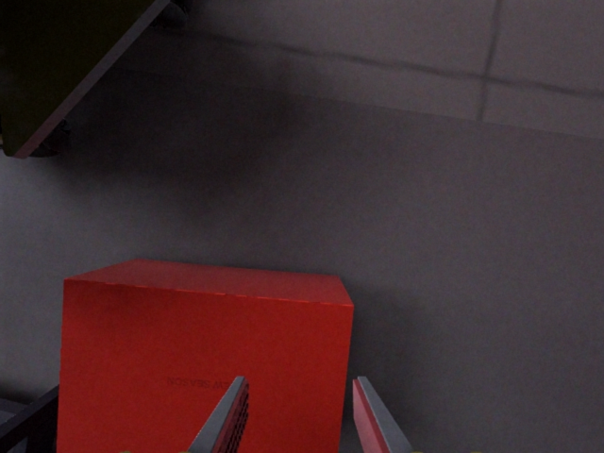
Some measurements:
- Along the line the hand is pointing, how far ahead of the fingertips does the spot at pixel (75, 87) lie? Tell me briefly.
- Estimated 4.8 cm.
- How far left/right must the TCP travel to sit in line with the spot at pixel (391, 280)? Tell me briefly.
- Estimate: 13.5 cm to the right.
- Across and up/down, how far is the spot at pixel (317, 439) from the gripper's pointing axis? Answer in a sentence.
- It's 1.7 cm to the right and 12.0 cm down in the gripper's frame.
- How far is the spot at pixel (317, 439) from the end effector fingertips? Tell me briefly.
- 18.1 cm.
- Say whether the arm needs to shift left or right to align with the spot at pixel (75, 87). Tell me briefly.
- My answer: left.
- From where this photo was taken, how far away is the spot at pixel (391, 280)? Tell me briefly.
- About 37.1 cm.
